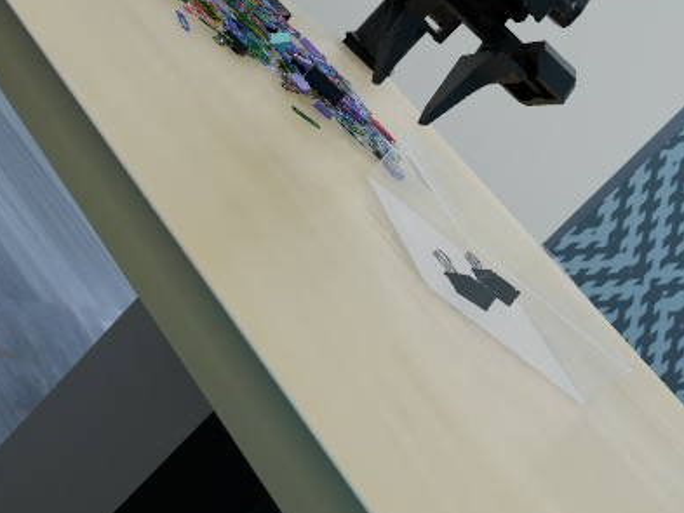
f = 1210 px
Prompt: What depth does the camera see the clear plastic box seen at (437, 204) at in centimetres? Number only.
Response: 71.0

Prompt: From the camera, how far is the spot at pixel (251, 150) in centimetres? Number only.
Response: 62.6

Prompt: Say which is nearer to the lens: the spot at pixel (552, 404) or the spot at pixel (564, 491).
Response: spot at pixel (564, 491)

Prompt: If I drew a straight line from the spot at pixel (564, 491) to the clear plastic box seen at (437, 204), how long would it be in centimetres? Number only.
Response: 20.5

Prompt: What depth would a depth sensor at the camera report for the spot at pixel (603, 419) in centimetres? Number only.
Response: 77.8

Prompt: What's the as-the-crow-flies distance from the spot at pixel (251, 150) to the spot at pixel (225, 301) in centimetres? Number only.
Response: 21.2

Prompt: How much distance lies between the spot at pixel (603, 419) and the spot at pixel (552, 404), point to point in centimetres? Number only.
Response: 9.3

